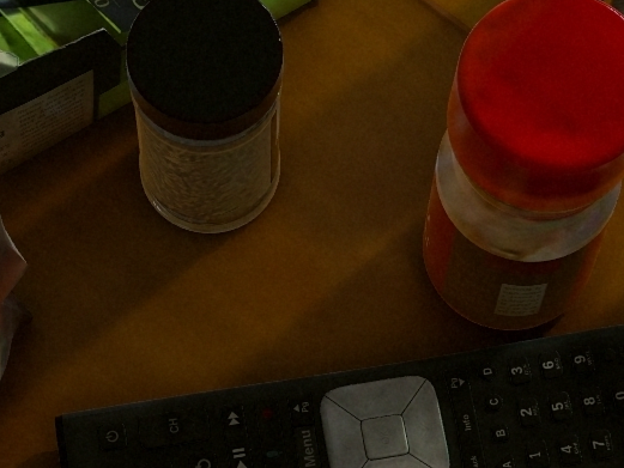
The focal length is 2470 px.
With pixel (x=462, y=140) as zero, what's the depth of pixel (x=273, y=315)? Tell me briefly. Close to 10.6 cm.
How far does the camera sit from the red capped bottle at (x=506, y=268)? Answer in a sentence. The camera is 71.1 cm from the red capped bottle at (x=506, y=268).
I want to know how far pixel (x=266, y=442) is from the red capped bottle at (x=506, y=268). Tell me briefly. ~8.6 cm
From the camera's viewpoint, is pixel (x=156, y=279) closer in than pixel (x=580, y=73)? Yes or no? No
